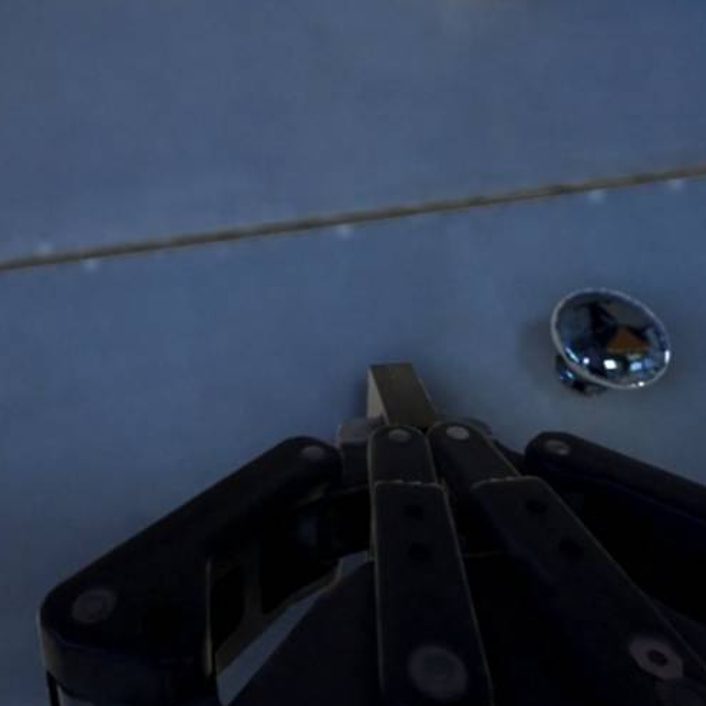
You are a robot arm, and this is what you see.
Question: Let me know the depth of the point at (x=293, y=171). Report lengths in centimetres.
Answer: 22.6 cm

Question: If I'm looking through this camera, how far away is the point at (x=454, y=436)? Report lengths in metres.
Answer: 0.127 m

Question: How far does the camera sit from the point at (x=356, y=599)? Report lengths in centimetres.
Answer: 9.0 cm

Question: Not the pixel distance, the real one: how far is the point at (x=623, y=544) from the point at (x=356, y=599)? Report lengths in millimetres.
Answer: 62 mm

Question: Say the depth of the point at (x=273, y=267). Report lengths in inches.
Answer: 8.0 in

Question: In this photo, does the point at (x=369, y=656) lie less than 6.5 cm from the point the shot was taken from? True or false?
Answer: false

